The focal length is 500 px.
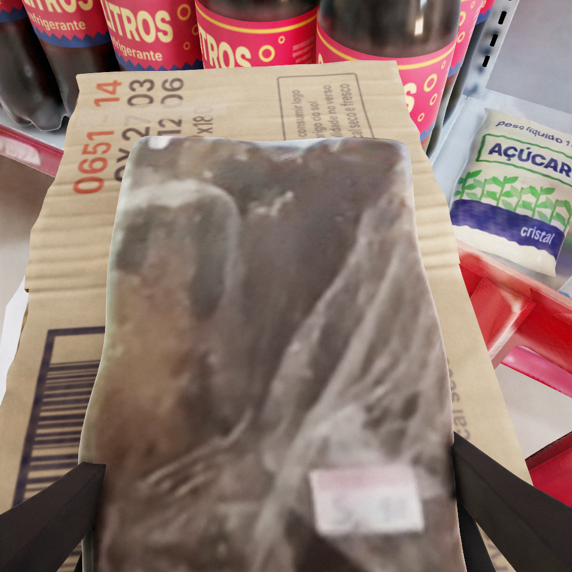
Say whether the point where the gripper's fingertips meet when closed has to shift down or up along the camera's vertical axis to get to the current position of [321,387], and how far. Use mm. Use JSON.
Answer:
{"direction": "up", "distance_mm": 18}

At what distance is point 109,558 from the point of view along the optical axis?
9.3 cm

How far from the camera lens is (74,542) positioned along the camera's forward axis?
89mm

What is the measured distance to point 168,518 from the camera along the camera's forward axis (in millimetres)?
97

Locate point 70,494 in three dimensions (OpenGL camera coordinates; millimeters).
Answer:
(-39, -37, -90)

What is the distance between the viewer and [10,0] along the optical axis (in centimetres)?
48.0

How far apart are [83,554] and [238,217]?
0.282 ft

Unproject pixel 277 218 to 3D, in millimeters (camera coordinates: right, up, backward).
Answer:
(-2, 19, -138)

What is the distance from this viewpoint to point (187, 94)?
248 mm

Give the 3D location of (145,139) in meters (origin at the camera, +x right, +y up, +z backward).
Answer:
(-0.043, 0.045, -0.154)

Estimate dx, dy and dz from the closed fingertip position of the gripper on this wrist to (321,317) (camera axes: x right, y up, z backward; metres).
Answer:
(0.010, 0.033, 0.006)

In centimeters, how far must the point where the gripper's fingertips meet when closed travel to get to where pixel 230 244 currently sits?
5.3

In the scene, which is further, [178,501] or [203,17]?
[203,17]

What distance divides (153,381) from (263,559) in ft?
0.144

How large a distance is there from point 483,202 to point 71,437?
460 millimetres

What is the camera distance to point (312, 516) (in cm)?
9.6

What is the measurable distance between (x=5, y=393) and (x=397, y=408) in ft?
0.417

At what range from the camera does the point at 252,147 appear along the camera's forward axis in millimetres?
153

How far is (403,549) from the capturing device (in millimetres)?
94

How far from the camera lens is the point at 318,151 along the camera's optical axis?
0.495 feet

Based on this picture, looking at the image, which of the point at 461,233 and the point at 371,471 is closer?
the point at 371,471

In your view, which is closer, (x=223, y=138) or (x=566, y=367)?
(x=223, y=138)

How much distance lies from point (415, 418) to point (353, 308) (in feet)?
0.096

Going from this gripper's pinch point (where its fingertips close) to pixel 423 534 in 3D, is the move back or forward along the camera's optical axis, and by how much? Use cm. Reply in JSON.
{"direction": "back", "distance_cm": 3.1}

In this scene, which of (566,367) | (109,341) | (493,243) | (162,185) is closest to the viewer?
(109,341)

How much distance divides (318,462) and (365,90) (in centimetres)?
20.2

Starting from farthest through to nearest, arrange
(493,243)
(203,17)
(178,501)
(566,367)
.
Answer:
(493,243) → (203,17) → (566,367) → (178,501)
